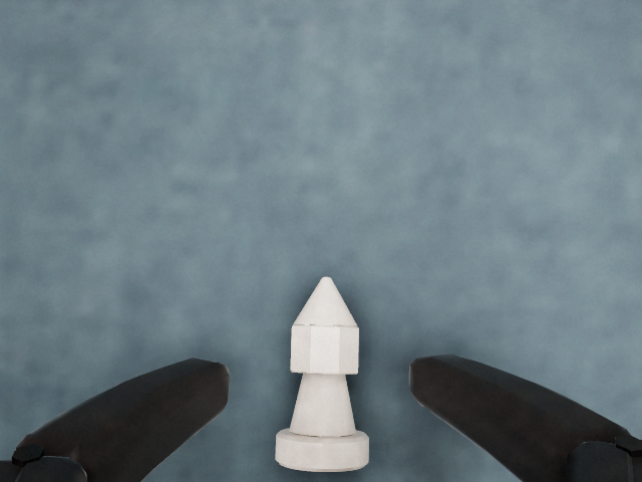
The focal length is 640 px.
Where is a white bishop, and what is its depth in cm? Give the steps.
Location: (331, 332)
Opposite edges: (322, 279), (322, 471)
Apparent size = 471 - 279 = 192 px
True size ≈ 4.4 cm
Depth = focal length × true size / apparent size = 640 × 4.4 / 192 = 14.7 cm
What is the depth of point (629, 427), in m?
0.163
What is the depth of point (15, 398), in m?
0.164
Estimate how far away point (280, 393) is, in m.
0.164
